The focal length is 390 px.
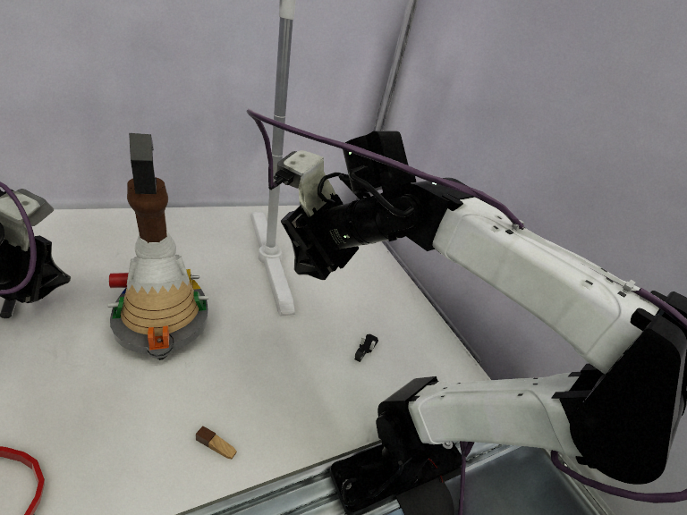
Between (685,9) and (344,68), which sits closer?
(685,9)

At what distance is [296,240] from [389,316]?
38.4 cm

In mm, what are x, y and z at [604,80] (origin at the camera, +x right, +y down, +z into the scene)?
(377, -255, 531)

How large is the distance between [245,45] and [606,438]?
92.4 centimetres

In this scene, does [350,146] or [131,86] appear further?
[131,86]

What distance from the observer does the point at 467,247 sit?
1.155 feet

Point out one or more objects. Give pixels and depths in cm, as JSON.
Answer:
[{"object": "wedge", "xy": [224, 446], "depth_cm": 53.9}]

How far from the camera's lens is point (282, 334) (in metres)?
0.73

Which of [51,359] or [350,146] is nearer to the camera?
[350,146]

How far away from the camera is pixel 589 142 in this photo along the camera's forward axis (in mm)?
555

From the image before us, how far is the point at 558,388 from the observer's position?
33.3 centimetres

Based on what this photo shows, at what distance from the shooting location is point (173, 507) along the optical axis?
481mm

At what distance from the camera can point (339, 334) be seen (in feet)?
2.48

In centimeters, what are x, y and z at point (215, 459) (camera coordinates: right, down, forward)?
(-17.0, 27.0, 53.3)

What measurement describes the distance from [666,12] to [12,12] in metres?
1.00

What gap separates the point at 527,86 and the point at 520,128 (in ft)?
0.23

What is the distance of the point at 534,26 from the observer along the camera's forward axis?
62.9 centimetres

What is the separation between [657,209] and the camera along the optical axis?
0.48m
